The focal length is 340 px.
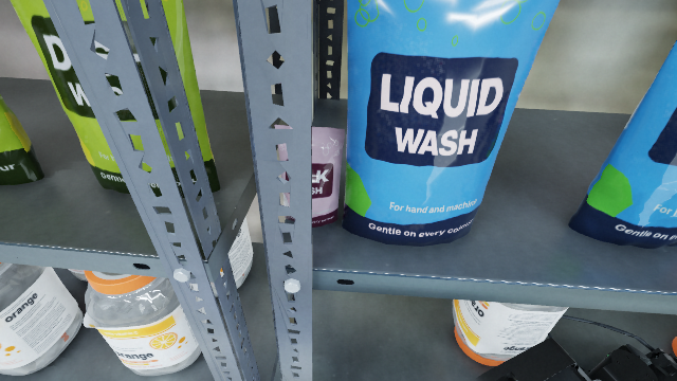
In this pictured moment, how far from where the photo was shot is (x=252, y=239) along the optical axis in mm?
1370

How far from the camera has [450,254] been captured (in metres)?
0.31

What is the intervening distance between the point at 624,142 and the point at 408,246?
7.84 inches

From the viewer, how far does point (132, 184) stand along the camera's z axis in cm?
24.0

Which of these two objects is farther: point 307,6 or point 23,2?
point 23,2

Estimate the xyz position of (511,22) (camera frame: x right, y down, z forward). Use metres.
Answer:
(0.111, -0.107, 0.217)

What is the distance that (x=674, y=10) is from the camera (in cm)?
77.9

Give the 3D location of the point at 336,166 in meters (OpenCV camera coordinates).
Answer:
(-0.001, -0.021, 0.301)

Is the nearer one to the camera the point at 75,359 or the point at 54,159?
the point at 54,159

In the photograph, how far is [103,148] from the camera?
315 millimetres

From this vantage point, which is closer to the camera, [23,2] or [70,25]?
[70,25]

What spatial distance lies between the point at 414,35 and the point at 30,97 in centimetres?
64.6

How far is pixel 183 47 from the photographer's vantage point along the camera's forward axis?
0.917ft

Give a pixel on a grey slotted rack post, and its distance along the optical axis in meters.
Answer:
[255, 90], 0.191 meters

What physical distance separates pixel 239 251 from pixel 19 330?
34.2 cm

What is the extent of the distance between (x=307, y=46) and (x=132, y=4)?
3.70 inches

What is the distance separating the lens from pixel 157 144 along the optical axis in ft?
0.72

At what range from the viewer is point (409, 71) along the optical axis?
0.23 meters
